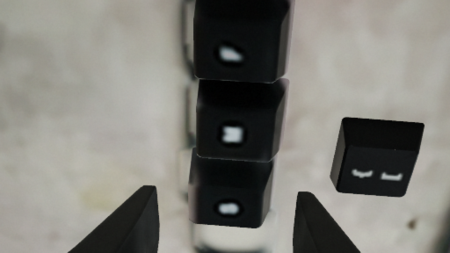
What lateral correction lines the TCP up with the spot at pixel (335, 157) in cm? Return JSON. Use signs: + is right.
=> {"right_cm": 2.3}
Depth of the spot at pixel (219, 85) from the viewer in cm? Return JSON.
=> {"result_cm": 10.6}
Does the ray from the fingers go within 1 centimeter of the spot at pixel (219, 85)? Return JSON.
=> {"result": false}
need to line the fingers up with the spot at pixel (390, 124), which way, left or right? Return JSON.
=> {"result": "right"}
